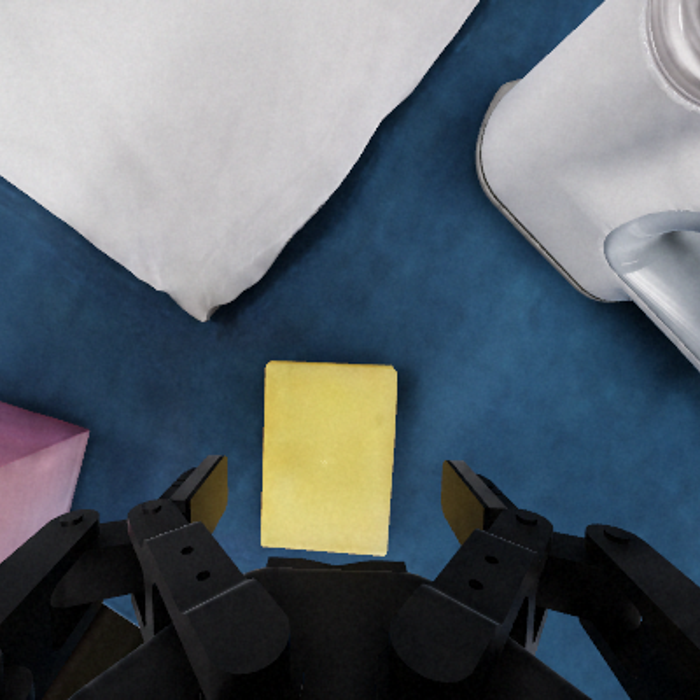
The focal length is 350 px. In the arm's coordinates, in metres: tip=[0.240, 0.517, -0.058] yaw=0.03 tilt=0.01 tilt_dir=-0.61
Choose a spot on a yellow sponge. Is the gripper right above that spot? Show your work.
Yellow sponge: pixel (347, 492)
Where the gripper would land: (332, 445)
Gap right in the image ≈ 0.007 m
Gap up in the image ≈ -0.024 m
Image right, in the arm's axes = (cos(yaw), sin(yaw)) = (cos(0.03), sin(0.03)) = (1.000, 0.030)
Image up, in the arm's axes = (-sin(yaw), cos(yaw)) = (-0.030, 1.000)
Move = gap right × image right + gap up × image up = 0.007 × (1.000, 0.030) + (-0.024) × (-0.030, 1.000) = (0.008, -0.024) m
Target = tip + move = (0.240, 0.517) + (0.008, -0.024) = (0.248, 0.493) m
Length of the move = √(0.008² + (-0.024)²) = 0.025 m
Lined up (within 0.02 m)? 0.025 ≥ 0.02, so no
